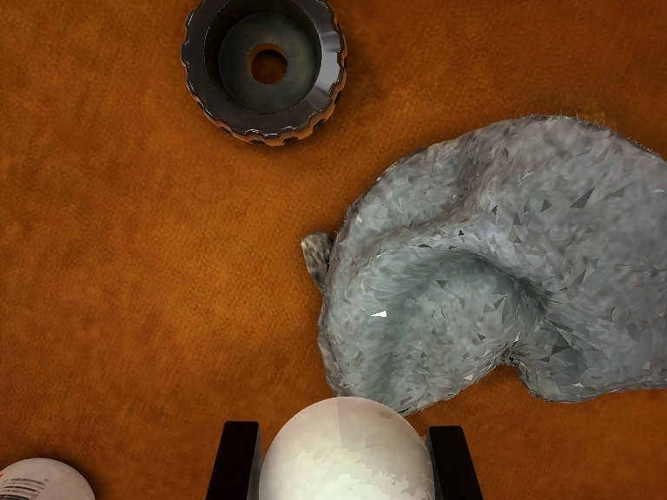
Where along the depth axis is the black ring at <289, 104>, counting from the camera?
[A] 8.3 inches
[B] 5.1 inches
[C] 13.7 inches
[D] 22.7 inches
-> A
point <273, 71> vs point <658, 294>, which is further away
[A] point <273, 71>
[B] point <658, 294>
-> A
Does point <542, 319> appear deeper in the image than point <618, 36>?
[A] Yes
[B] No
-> B
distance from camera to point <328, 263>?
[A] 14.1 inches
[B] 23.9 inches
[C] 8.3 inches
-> C
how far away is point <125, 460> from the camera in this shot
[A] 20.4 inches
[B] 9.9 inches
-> B
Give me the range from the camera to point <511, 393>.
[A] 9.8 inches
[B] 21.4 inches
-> A
